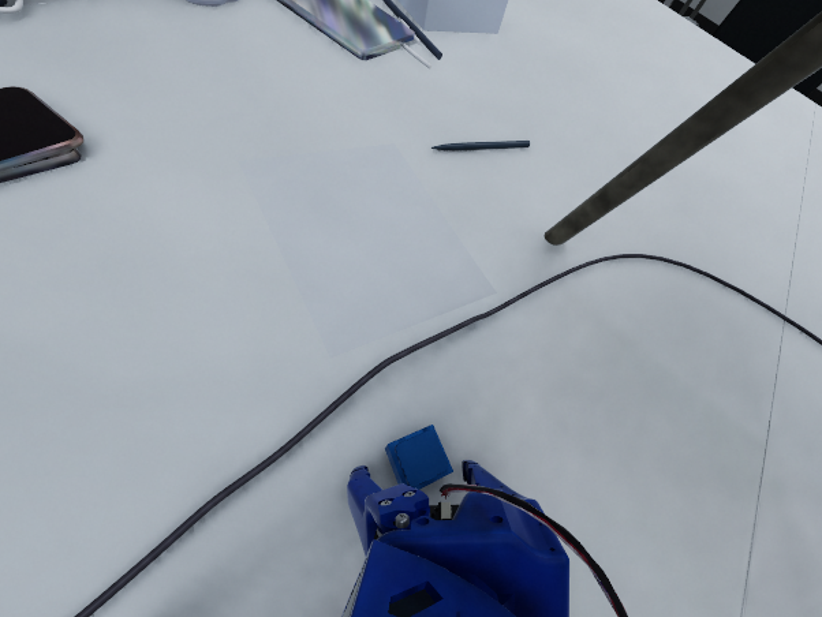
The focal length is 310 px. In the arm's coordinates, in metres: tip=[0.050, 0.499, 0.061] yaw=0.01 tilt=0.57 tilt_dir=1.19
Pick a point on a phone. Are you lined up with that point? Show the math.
Phone: at (3, 115)
Where the gripper would land: (436, 466)
Offset right in the image ≈ -0.330 m
Offset up in the image ≈ 0.232 m
Image right, in the arm's axes = (cos(yaw), sin(yaw)) = (cos(0.01), sin(0.01)) = (1.000, 0.010)
Image up, in the arm's axes = (-sin(yaw), cos(yaw)) = (-0.010, 1.000)
Move = offset right * image right + offset up * image up = -0.330 * (1.000, 0.010) + 0.232 * (-0.010, 1.000) = (-0.332, 0.229) m
New position = tip + move = (0.050, 0.499) + (-0.332, 0.229) = (-0.282, 0.728) m
Length of the move = sqrt((-0.332)^2 + 0.229^2) = 0.403 m
Lined up (within 0.02 m)? 0.403 >= 0.02, so no
